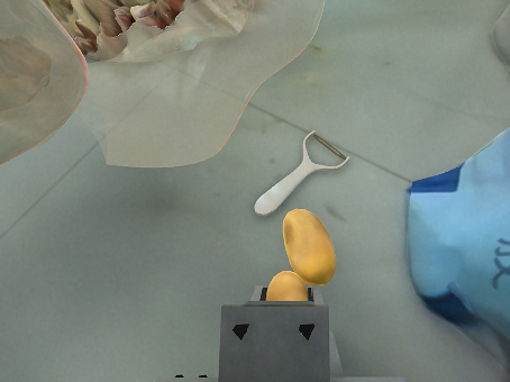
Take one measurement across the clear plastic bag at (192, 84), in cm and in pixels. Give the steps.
Actual size ≈ 33.3 cm
Opposite edges: (96, 139), (322, 12)
Size in pixels = √((322 − 96)² + (139 − 12)²) = 259 px
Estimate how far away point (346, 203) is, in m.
0.307
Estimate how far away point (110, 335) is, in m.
0.256
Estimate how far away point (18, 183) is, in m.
0.316
